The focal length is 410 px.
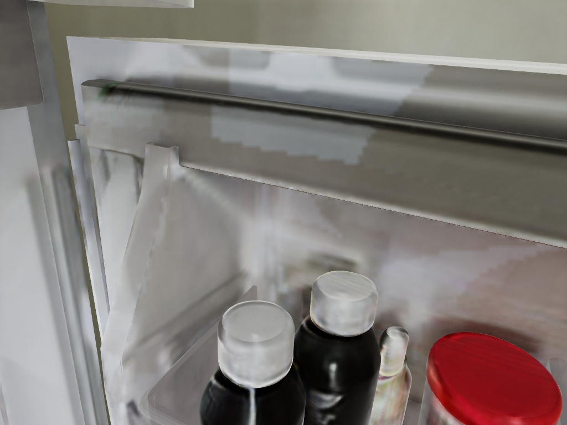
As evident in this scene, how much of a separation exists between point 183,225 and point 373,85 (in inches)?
3.92

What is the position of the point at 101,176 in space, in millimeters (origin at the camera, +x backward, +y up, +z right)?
(-193, 17, -86)

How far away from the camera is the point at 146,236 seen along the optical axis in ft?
0.553

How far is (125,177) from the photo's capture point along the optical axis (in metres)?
0.187

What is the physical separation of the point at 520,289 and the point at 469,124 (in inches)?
4.45

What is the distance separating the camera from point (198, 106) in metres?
0.157

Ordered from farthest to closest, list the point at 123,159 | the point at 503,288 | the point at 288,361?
the point at 503,288 > the point at 123,159 > the point at 288,361

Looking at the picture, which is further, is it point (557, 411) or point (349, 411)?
point (349, 411)

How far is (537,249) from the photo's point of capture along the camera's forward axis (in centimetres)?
19.2

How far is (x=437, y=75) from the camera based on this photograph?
13.0cm

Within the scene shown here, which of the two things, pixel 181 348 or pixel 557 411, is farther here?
pixel 181 348

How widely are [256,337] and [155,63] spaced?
12.0 centimetres

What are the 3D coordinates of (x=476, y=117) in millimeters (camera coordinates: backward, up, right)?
(-129, 30, 61)

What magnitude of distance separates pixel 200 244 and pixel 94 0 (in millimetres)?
112

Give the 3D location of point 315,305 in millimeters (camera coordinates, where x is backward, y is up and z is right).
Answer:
(-186, -42, 15)

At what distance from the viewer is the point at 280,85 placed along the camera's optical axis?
15.3 cm

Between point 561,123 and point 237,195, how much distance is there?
0.146m

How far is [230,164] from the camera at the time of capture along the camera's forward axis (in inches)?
6.28

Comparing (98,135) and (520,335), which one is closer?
(98,135)

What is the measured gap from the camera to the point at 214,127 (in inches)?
6.19

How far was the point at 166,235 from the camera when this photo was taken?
17.4cm

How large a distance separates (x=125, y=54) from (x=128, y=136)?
0.036 m

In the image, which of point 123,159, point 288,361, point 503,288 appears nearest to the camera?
point 288,361
